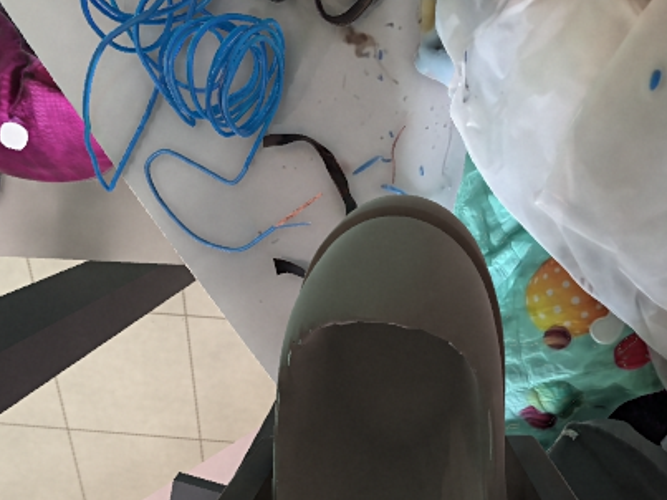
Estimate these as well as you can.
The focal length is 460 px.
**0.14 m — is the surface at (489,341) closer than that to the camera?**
Yep.

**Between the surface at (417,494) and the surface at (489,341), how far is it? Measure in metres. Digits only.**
0.041

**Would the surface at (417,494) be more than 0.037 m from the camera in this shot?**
Yep.

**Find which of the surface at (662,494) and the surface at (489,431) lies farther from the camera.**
surface at (662,494)

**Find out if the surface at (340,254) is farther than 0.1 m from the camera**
Nope.

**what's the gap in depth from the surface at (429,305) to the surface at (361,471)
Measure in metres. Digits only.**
0.035

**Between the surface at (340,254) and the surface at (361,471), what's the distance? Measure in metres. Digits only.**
0.051

